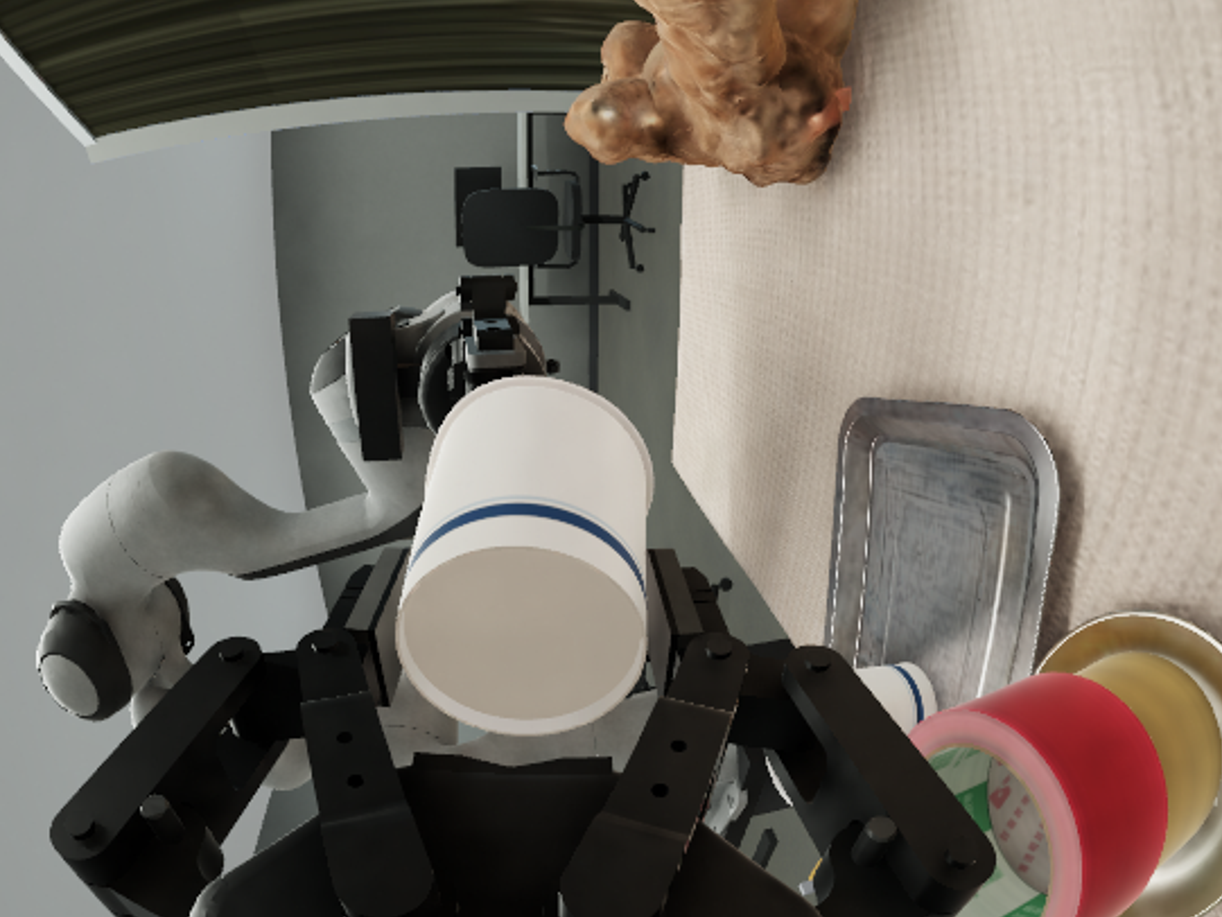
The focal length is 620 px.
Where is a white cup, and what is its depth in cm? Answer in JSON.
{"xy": [550, 531], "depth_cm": 11.8}
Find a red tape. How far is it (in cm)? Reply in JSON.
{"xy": [1058, 721], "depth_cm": 11.5}
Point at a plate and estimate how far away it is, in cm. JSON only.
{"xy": [1089, 647], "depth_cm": 16.7}
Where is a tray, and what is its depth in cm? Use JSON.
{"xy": [931, 579], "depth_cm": 28.7}
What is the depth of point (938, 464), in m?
0.286
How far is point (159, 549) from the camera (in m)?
0.434
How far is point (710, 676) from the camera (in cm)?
10.0
